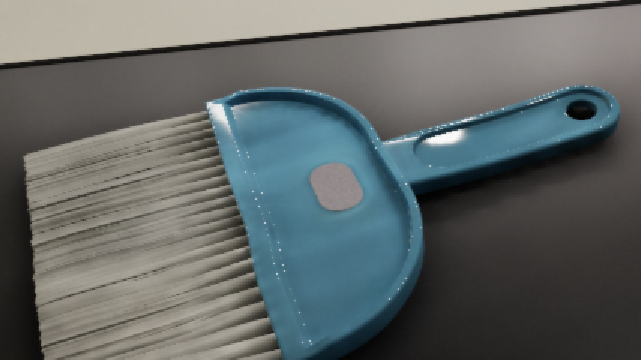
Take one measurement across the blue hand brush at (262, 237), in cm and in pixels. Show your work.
Actual size: about 19.7 cm
Endpoints: (36, 305), (612, 134)
Size in pixels = sqrt((612 - 36)^2 + (305 - 134)^2) = 601 px
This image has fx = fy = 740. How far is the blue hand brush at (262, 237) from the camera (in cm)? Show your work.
Distance = focal length * actual size / size in pixels = 740 * 19.7 / 601 = 24.3 cm
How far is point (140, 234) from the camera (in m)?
0.241
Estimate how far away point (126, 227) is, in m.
0.244
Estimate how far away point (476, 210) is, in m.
0.250
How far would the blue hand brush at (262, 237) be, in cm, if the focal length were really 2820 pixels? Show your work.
Distance = focal length * actual size / size in pixels = 2820 * 19.7 / 601 = 92.4 cm
